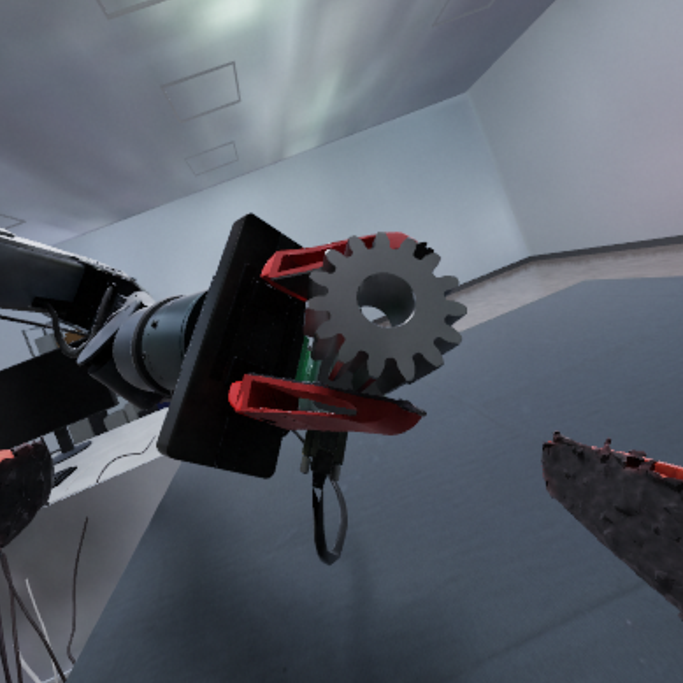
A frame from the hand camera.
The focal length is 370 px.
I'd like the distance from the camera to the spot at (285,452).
Around 55.8 cm
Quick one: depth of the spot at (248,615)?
Around 31.1 cm
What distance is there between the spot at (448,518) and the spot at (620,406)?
Around 20.4 cm
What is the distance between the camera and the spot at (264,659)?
Around 27.5 cm
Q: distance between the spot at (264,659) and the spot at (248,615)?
Around 4.2 cm
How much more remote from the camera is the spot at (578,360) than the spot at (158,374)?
Around 33.5 cm
